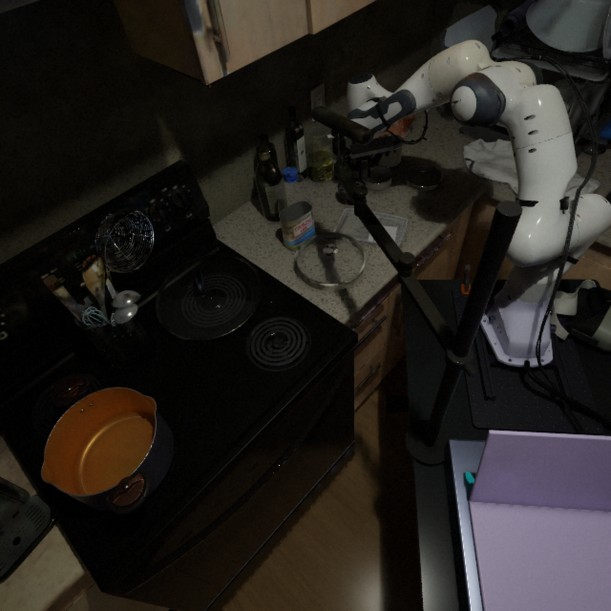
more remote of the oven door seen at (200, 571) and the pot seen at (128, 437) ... the oven door
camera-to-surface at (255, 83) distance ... 1357 millimeters
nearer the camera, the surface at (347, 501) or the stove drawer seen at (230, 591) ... the stove drawer seen at (230, 591)
